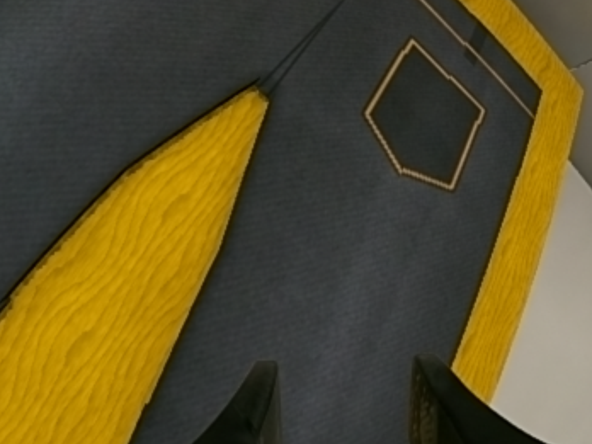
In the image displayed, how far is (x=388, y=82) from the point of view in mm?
255

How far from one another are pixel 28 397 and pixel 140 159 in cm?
9.7

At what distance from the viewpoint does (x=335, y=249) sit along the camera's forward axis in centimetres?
22.3

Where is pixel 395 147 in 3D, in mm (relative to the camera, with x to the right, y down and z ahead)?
(48, -37, 249)

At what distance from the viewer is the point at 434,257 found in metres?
0.249

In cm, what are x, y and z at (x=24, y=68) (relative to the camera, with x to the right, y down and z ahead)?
(-10.3, -5.7, 17.4)

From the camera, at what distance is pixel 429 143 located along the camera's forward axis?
0.856 feet

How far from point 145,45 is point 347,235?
0.119 m

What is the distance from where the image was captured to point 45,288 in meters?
0.170

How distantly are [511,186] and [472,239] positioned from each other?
5.0 centimetres

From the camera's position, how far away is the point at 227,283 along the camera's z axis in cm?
19.8

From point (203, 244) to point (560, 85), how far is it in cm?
29.5

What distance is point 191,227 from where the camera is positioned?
20.0 cm

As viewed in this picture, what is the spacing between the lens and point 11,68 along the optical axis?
0.171 metres

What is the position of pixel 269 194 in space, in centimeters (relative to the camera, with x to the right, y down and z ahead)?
(-1.1, -1.1, 21.3)

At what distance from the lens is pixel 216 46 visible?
0.213 m

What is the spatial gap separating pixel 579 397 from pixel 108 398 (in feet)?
1.443

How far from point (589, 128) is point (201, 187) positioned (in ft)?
1.395
